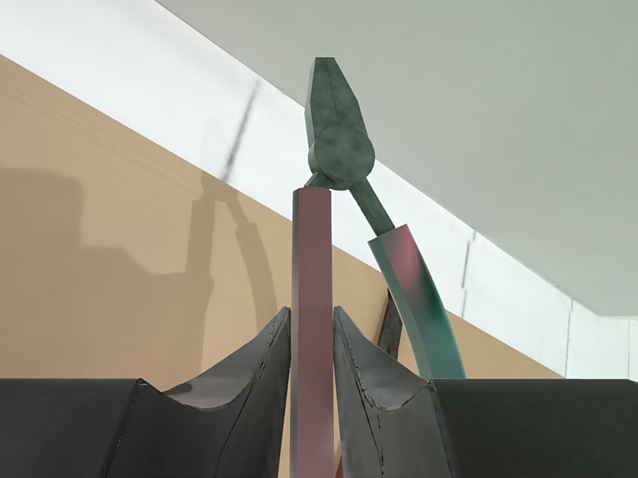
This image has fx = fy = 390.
The estimated distance from the pink-and-teal handled pliers at <431, 347> to the surface at <209, 309> is sixteen centimetres.
The estimated depth of the pink-and-teal handled pliers at <431, 347> from the camera is fifteen centimetres.
Looking through the camera, the surface at <483, 367> is about forty-five centimetres away.
Of the surface at <81, 431> and the surface at <209, 309>, the one farther from the camera is the surface at <209, 309>.
